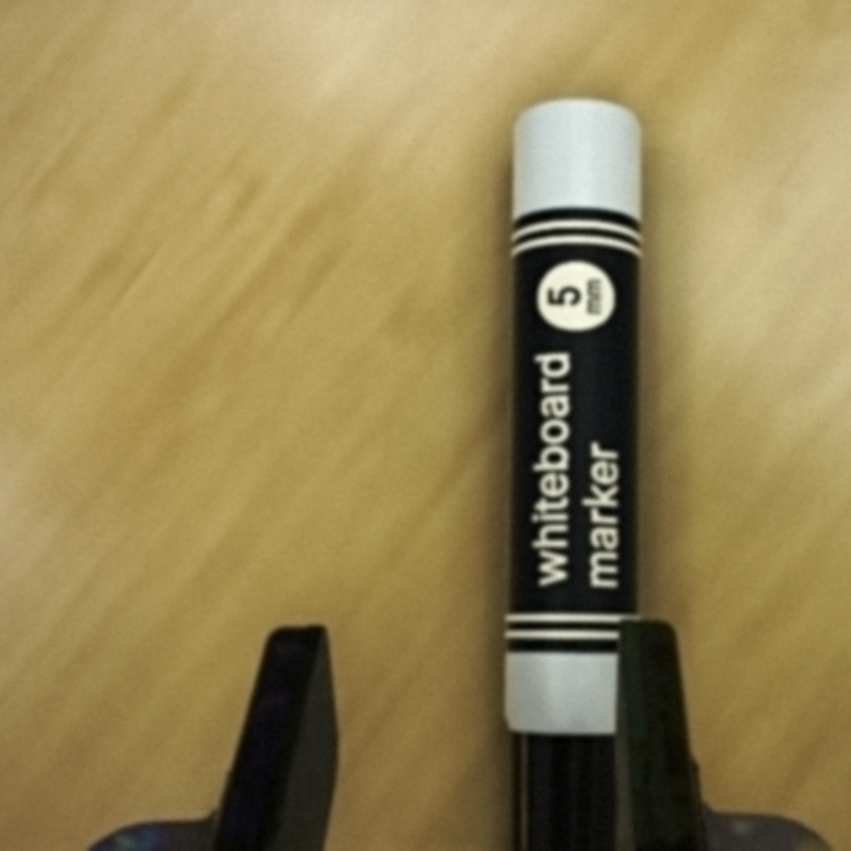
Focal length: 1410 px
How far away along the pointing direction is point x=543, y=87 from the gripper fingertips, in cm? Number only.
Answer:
9.1
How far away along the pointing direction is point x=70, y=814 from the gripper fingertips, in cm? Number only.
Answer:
2.1
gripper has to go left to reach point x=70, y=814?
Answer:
Yes.
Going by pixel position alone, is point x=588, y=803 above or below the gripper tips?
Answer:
Below.
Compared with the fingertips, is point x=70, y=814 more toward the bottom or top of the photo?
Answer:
Bottom.
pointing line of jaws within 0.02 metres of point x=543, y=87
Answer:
No.
